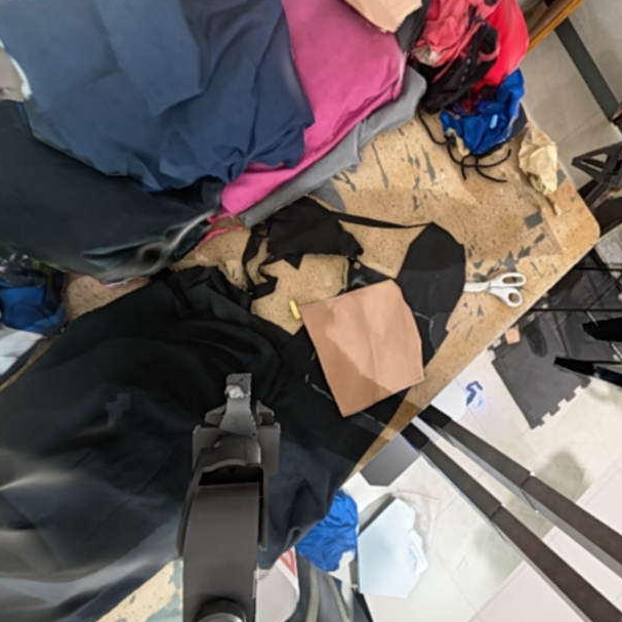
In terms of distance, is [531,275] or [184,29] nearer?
[184,29]

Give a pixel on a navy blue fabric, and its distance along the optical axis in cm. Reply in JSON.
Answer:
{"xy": [180, 90], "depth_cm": 31.0}

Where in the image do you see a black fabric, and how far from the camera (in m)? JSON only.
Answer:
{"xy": [117, 216], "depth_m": 0.337}

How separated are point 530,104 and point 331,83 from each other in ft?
6.29

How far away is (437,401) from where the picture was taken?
4.032 feet

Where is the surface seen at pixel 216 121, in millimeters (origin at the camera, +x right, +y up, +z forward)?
(-132, 267, 330)

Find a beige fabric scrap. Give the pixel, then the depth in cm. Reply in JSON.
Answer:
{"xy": [540, 177], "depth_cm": 60.2}

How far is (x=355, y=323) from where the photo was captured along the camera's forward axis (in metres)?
0.56

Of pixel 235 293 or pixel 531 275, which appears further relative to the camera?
pixel 531 275

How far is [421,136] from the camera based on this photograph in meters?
0.57

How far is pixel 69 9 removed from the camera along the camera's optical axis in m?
0.26

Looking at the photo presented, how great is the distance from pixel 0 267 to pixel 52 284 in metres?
0.07

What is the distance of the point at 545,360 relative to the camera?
161.0 centimetres

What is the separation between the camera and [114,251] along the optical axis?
339mm

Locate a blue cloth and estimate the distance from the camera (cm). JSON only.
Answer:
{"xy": [32, 311], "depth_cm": 42.0}

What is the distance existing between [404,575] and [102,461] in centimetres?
173.8

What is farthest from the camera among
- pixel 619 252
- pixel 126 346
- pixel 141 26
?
pixel 619 252

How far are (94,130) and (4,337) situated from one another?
356 millimetres

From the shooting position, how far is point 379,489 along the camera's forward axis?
1.49 meters

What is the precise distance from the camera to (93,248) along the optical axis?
1.077 ft

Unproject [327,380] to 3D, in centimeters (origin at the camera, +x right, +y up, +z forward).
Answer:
(3.4, -14.0, 55.9)
